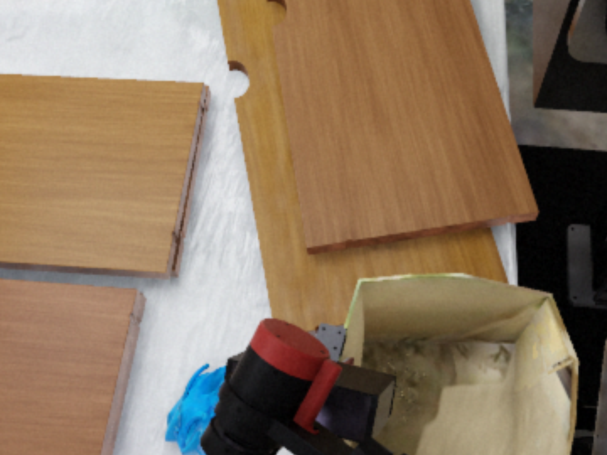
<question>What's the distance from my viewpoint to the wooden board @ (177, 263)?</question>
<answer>105.6 cm.</answer>
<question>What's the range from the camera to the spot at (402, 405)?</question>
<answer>93.8 cm.</answer>
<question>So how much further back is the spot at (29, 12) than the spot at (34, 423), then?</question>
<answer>38.5 cm.</answer>
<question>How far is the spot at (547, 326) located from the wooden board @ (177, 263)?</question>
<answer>49.8 cm.</answer>
